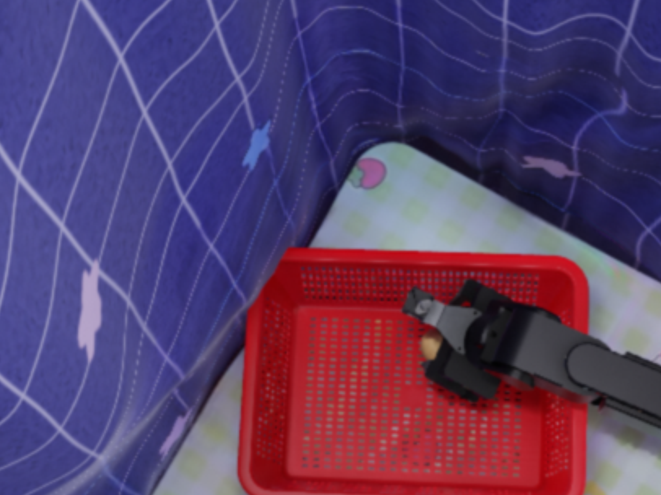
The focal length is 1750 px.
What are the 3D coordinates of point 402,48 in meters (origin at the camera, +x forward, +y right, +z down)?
(1.620, 0.066, -0.183)

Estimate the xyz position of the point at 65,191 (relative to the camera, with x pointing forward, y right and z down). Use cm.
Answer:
(111.5, -16.9, -3.6)

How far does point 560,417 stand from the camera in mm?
1804

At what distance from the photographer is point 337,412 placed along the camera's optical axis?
1883 mm

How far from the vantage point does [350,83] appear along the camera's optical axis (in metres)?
1.759

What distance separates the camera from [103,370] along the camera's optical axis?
4.141 feet

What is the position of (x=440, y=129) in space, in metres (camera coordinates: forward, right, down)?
(1.862, 0.116, -0.125)

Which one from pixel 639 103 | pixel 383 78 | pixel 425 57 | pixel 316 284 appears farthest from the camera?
pixel 316 284

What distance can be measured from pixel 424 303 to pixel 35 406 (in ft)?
2.205

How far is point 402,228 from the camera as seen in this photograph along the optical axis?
193.9cm

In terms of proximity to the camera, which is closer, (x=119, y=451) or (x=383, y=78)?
(x=119, y=451)

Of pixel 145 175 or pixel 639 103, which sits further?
pixel 639 103

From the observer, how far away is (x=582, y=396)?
1.687 m

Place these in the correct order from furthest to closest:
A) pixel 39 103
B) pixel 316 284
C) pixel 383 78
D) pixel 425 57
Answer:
pixel 316 284
pixel 383 78
pixel 425 57
pixel 39 103

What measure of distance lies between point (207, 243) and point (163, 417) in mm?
273

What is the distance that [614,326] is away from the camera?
1.895 m

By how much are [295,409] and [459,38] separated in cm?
54.4

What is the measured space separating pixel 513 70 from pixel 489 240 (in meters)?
0.418

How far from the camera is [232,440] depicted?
188.9cm

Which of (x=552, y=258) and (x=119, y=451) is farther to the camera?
(x=552, y=258)

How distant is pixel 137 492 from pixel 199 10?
0.642m

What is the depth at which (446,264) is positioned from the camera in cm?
181.5

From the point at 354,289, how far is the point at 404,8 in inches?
17.16
